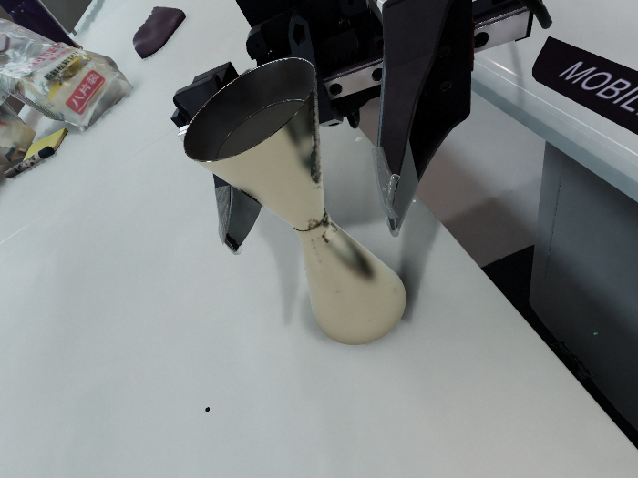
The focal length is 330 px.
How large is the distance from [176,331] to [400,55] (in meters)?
0.20

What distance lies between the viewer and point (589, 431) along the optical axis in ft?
0.41

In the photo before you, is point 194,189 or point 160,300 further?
point 194,189

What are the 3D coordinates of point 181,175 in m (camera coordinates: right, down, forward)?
(-0.151, -0.066, 0.347)

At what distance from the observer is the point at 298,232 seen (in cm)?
13.1

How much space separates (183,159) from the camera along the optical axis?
0.37m

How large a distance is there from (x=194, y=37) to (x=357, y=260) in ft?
2.21

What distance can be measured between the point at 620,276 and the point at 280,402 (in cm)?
48.2

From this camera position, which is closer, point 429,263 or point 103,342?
point 429,263

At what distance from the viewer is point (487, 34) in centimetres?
14.9

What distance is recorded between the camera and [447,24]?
0.13 m

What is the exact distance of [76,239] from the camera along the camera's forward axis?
0.35 metres

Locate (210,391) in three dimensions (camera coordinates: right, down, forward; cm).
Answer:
(-6.5, 9.1, 18.1)

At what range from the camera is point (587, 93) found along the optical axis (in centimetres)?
22.4

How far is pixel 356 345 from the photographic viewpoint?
0.562 ft

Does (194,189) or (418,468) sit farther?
(194,189)

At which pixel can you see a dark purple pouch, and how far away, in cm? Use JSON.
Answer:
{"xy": [167, 18], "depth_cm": 74.6}

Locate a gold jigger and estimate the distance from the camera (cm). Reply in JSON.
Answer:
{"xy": [243, 147], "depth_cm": 10.8}

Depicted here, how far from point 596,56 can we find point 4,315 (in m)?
0.55
